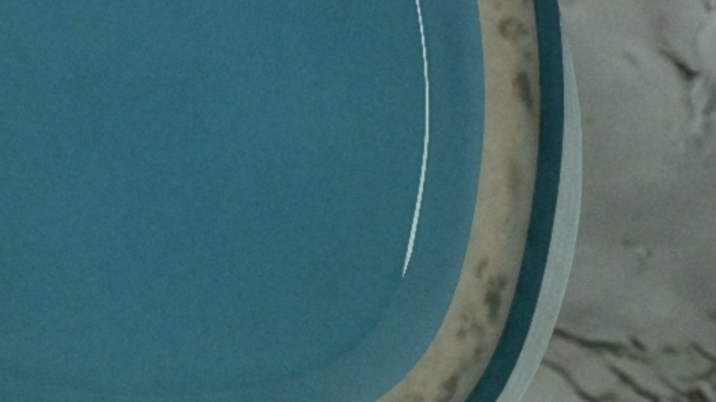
What is the depth value of the surface at (405, 93)? It's roughly 11.0 cm from the lens.
how far between the surface at (18, 276) and the surface at (314, 162) My estimate is 2.1 cm.
Depth to the surface at (314, 162), please. It's roughly 11.0 cm from the lens.
Q: distance between the surface at (275, 40) and the surface at (463, 75)? Looks like 1.2 cm.
